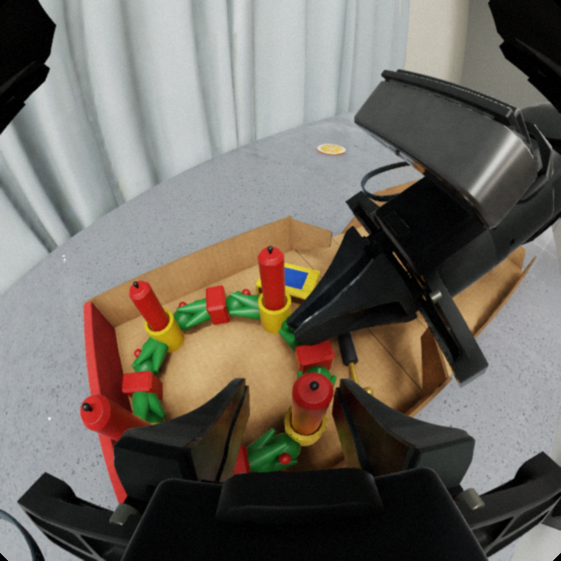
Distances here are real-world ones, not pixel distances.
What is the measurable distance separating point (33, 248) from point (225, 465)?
0.428 meters

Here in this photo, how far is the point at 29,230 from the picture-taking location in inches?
10.64

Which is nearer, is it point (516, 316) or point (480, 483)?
point (480, 483)

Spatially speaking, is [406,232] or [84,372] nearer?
[406,232]

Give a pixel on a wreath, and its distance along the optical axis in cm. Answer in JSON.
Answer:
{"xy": [151, 389], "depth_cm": 15.5}

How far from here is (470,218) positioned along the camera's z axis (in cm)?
9.7

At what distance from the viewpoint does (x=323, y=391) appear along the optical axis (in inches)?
3.70

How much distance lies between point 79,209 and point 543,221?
1.746ft

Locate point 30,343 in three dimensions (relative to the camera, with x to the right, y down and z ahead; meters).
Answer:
(-0.274, 0.069, 0.199)

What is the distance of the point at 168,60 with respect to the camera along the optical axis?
300 millimetres

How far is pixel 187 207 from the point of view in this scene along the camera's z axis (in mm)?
345

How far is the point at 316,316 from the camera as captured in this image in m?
0.153

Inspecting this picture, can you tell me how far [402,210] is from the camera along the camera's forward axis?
122 millimetres

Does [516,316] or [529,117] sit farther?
[516,316]

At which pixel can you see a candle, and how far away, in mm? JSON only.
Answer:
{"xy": [309, 407], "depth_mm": 92}

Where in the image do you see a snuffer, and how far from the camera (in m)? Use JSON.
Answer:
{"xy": [348, 359], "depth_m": 0.178}

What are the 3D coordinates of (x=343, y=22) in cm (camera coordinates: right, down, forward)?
(17.4, -71.7, 48.8)

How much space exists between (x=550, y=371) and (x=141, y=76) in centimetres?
65.7

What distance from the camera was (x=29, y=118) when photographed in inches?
8.31

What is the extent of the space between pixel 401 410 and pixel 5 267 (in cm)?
51.7
